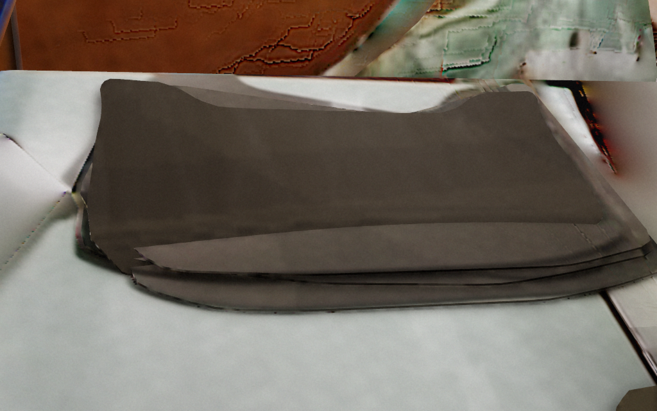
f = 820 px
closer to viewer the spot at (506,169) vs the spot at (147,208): spot at (147,208)
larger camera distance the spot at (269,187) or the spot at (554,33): spot at (554,33)
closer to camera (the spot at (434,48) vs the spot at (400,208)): spot at (400,208)
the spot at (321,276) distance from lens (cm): 41.5
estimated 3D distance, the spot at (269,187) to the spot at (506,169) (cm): 15.2
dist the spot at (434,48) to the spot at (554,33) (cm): 12.1
